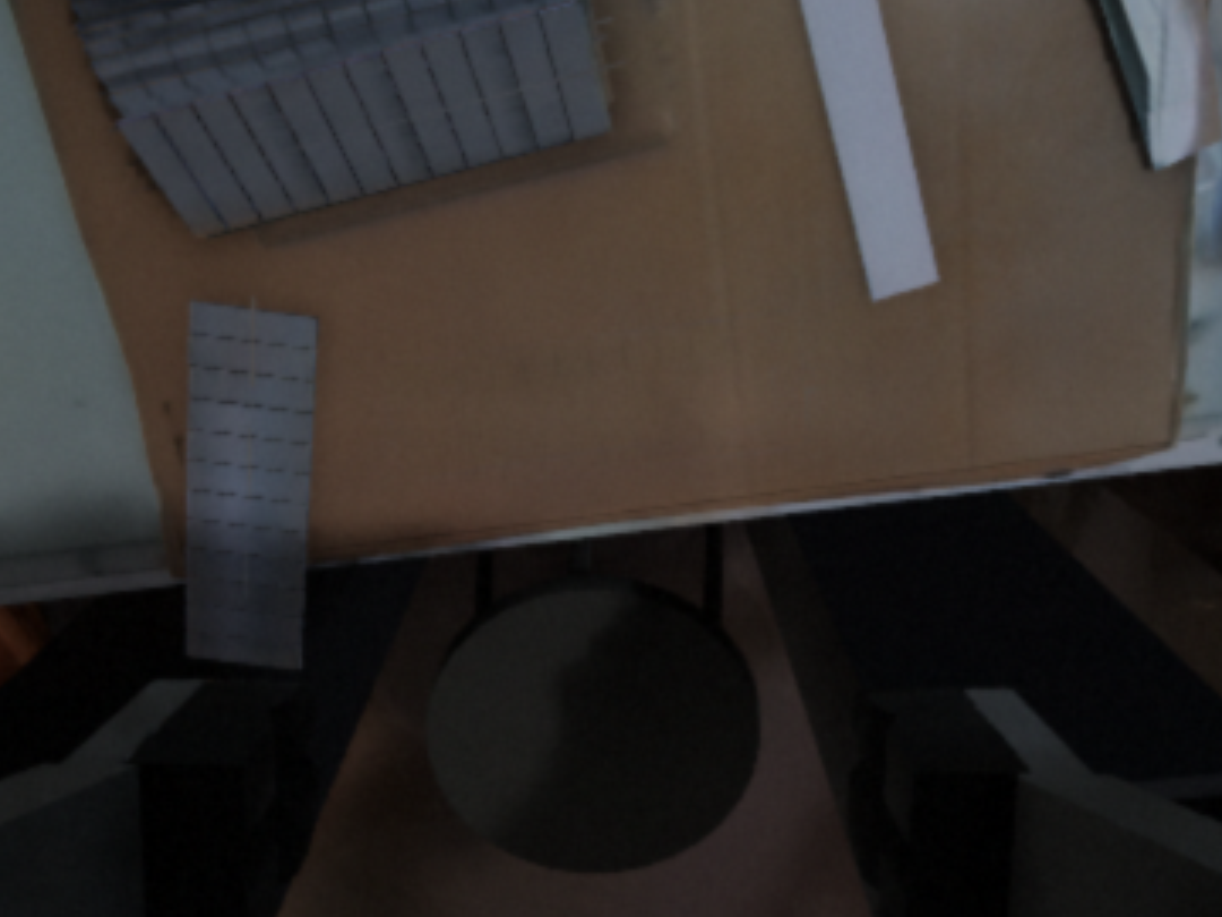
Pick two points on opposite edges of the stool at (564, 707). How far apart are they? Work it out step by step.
Physical size ≈ 27.3 cm
Endpoints: (424, 724), (756, 686)
Size in the image = √((756 − 424)² + (724 − 686)²) = 334 px
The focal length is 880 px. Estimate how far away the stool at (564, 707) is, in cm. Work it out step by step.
Distance = focal length × physical size ÷ size in the image = 880 × 27.3 ÷ 334 = 71.9 cm
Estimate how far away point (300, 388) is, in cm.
27.9
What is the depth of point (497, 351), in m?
0.278
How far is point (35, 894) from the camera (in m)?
0.063
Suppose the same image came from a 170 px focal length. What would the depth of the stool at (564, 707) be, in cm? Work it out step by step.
Distance = focal length × physical size ÷ size in the image = 170 × 27.3 ÷ 334 = 13.9 cm
